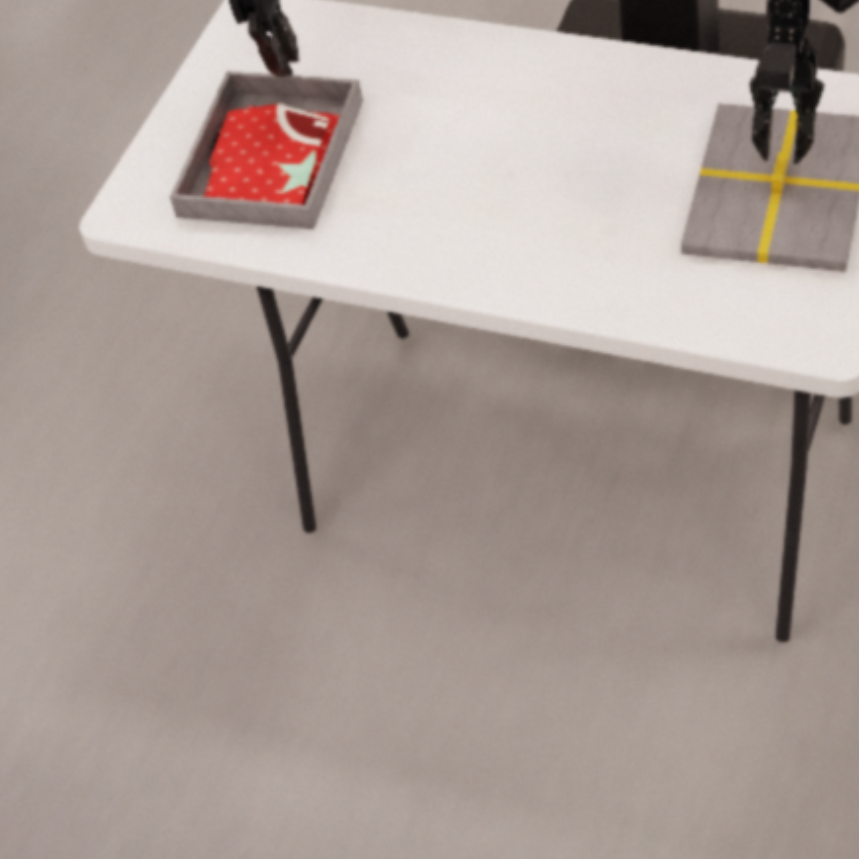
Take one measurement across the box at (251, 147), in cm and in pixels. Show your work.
True span ≈ 23.2 cm
Edges: (193, 142), (343, 155)
Apparent span = √((343 − 193)² + (155 − 142)²) = 151 px
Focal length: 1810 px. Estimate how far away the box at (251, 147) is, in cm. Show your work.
Depth = focal length × true span ÷ apparent span = 1810 × 23.2 ÷ 151 = 278.1 cm
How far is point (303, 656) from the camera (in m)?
3.127
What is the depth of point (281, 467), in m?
3.387
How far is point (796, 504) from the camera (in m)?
2.812
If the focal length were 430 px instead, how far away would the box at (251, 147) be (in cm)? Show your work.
Depth = focal length × true span ÷ apparent span = 430 × 23.2 ÷ 151 = 66.1 cm
